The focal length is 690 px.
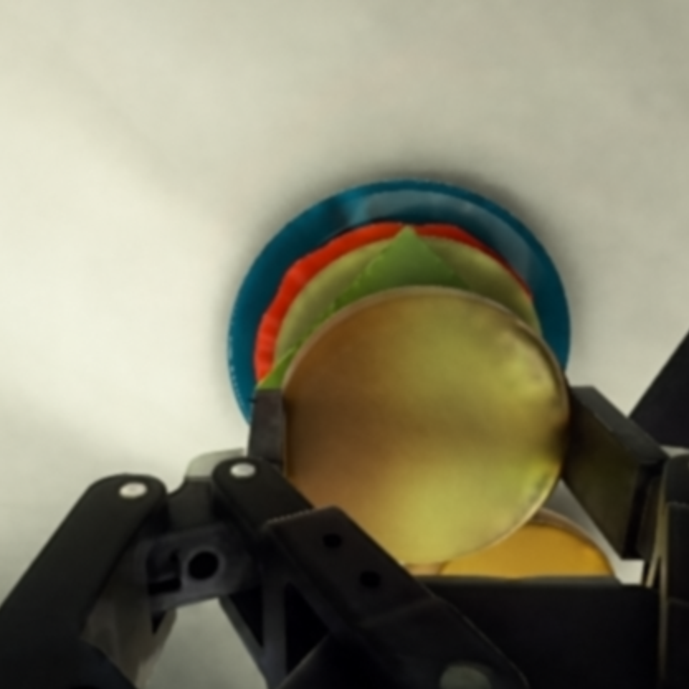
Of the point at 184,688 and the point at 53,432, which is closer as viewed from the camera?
the point at 53,432

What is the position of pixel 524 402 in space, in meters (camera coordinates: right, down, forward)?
(0.038, 0.013, 0.156)

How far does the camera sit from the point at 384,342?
14.9 cm

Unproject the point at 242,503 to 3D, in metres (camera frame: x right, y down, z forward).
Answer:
(-0.017, 0.025, 0.107)

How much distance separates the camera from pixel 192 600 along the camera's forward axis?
0.115 m

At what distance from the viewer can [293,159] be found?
195mm

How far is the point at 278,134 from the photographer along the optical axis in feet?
0.632

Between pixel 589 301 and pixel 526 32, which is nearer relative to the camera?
pixel 526 32

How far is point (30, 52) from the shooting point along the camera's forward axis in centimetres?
18.1

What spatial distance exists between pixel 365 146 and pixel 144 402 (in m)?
0.103

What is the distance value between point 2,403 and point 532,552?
0.170m

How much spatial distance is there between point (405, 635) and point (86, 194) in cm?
16.2

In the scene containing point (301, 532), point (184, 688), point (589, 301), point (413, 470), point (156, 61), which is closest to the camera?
point (301, 532)

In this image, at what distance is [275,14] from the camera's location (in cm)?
18.3

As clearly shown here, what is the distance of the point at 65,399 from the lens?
0.212 meters

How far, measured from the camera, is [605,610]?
0.092 m

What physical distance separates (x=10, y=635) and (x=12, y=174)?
5.95 inches
